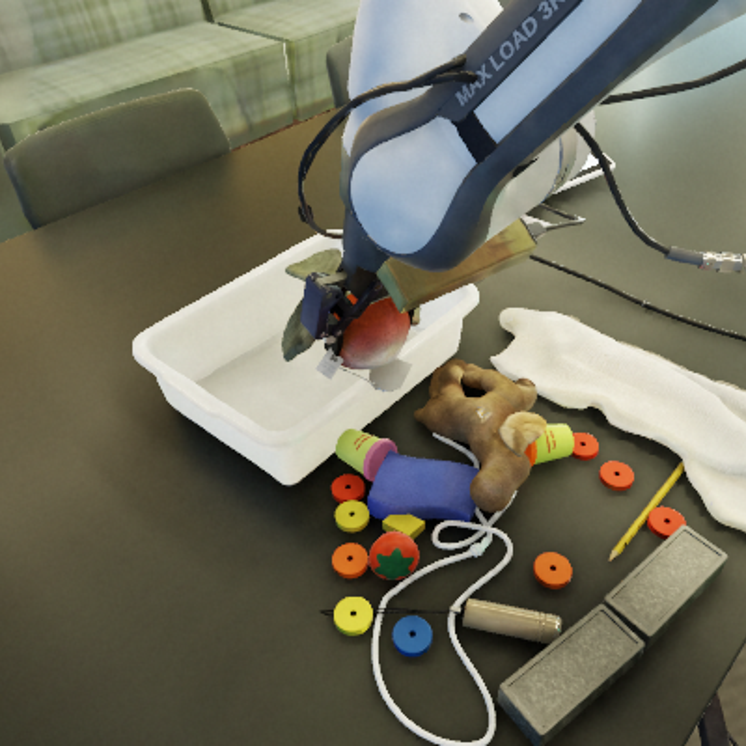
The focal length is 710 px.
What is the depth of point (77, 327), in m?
1.024
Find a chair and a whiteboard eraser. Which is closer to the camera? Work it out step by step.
Chair: pixel (40, 174), depth ≈ 124.1 cm
Whiteboard eraser: pixel (526, 692), depth ≈ 57.6 cm
Compare the depths: 57.6 < 124.1
Answer: whiteboard eraser
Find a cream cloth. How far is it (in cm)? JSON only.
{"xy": [638, 386], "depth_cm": 84.3}
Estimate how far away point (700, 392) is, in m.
0.798
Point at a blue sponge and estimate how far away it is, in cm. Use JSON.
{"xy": [420, 497], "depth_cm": 73.4}
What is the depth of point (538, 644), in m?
0.635
